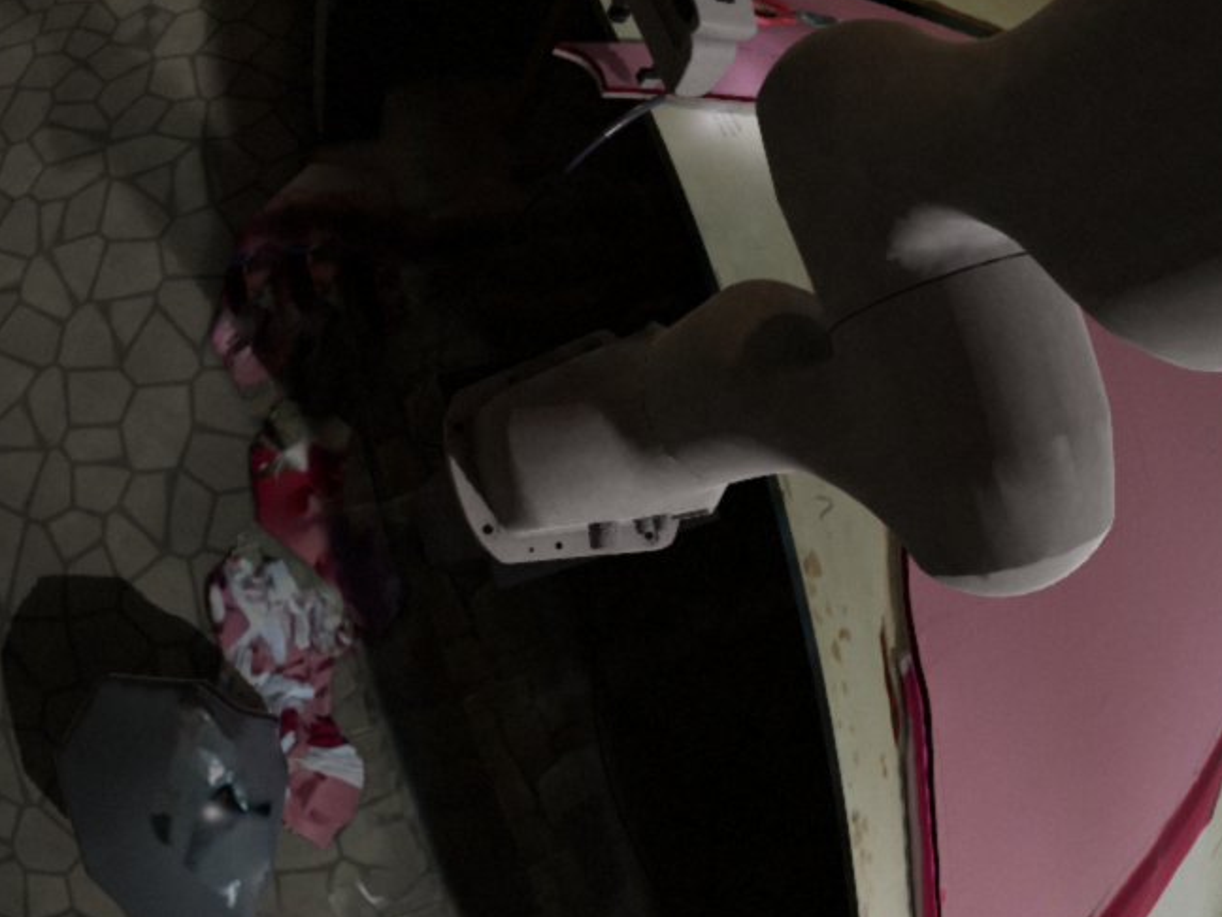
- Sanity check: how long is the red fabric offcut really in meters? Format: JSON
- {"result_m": 0.46}
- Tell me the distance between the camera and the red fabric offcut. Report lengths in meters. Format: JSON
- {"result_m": 1.31}
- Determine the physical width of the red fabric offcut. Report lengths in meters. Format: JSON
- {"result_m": 0.23}
